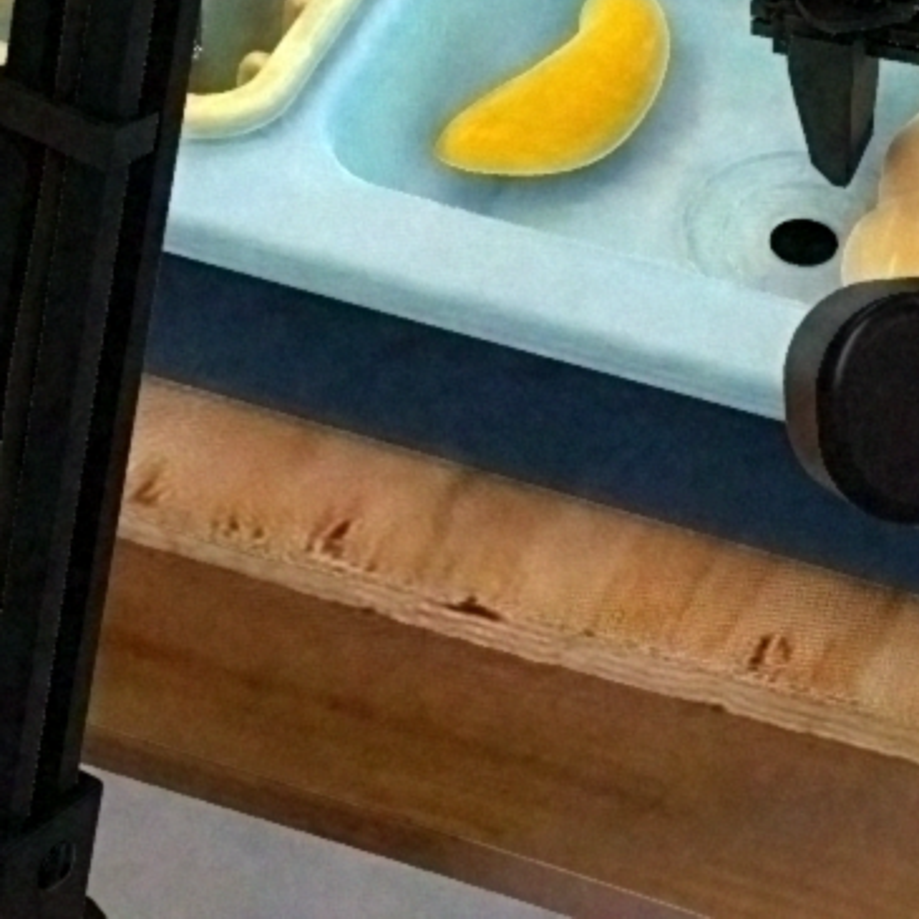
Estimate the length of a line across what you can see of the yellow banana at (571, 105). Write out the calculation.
Actual size ≈ 2.9 cm
Edge pixels: (535, 65), (612, 151)
Size in pixels = √((612 - 535)² + (151 - 65)²) = 115 px
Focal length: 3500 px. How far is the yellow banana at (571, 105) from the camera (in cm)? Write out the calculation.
Distance from the camera = focal length × actual size / size in pixels = 3500 × 2.9 / 115 = 88.3 cm
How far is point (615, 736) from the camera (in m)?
0.800
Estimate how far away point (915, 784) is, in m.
0.795
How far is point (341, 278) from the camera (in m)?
0.781
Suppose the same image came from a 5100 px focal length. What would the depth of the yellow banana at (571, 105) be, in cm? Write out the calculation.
Distance from the camera = focal length × actual size / size in pixels = 5100 × 2.9 / 115 = 128.6 cm
